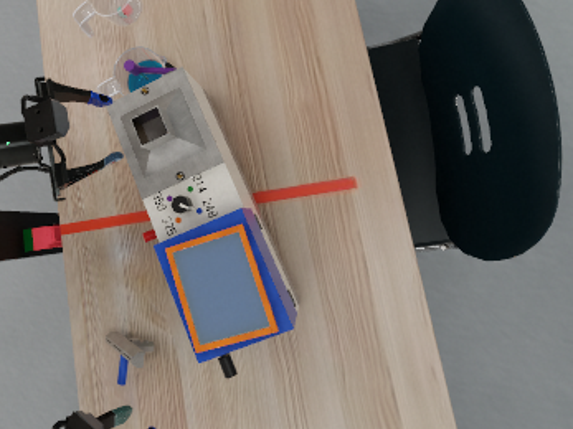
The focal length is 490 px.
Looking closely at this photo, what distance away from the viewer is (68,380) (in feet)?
5.41

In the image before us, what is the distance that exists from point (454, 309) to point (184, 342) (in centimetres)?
94.1

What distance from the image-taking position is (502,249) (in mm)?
833

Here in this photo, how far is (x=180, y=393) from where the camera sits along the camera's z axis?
0.88 metres

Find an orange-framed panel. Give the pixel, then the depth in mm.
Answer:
(233,274), 661 mm

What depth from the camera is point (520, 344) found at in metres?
1.57

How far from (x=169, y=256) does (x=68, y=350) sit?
1218mm

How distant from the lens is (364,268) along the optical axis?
857 millimetres

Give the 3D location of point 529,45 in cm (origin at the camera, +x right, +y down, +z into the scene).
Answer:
(33.3, -24.9, 77.4)

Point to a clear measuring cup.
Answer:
(124, 9)

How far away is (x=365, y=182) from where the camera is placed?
33.66 inches

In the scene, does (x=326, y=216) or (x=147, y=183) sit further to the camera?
(x=326, y=216)

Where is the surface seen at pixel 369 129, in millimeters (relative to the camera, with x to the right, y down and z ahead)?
(125, -146, 853)

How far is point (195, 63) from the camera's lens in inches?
34.13

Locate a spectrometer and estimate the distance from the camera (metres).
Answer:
[182,205], 0.675 metres

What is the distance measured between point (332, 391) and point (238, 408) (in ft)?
0.51

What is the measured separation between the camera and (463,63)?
0.91 meters

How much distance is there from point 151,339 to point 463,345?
39.31 inches

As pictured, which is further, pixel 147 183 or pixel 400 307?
pixel 400 307
